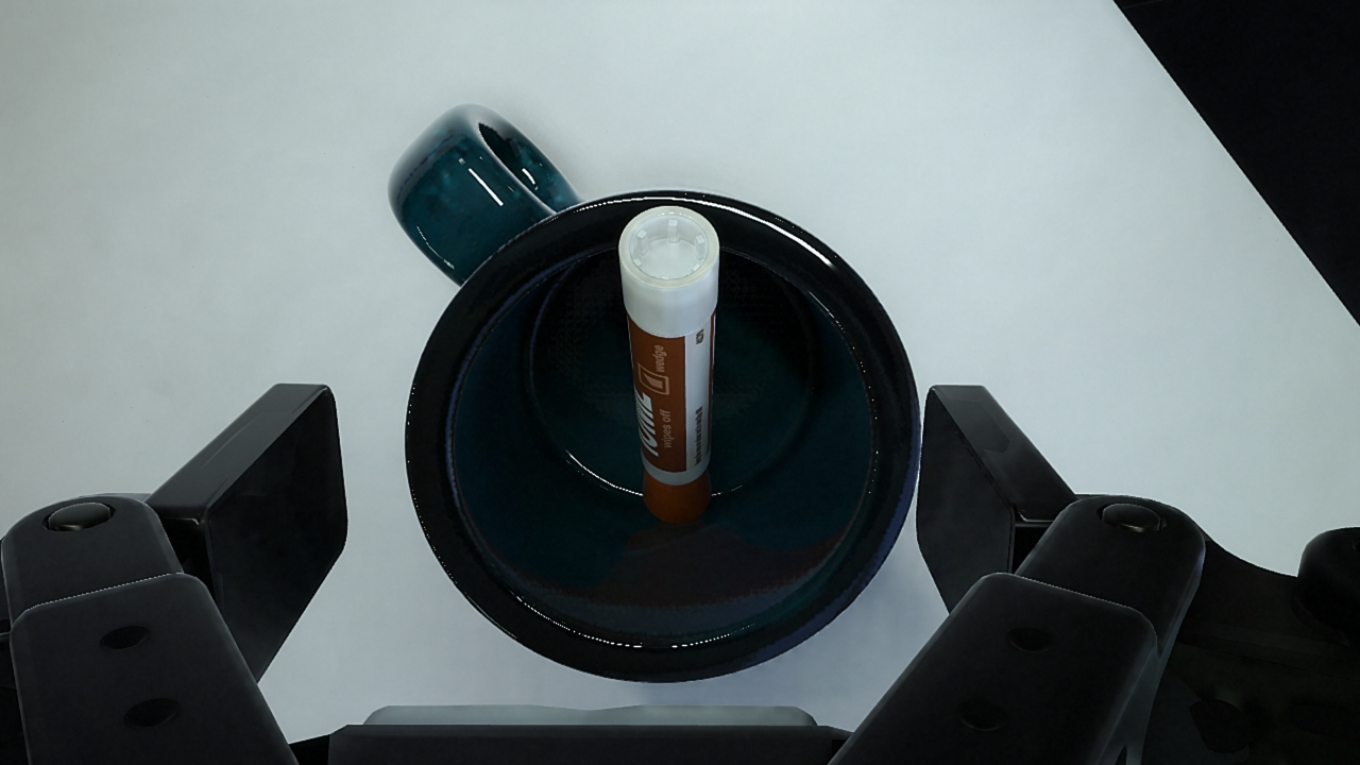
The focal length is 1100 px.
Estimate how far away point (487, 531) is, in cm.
23.2
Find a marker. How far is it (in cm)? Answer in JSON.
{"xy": [677, 397], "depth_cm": 23.0}
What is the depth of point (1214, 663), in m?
0.09
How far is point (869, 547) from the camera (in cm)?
22.5
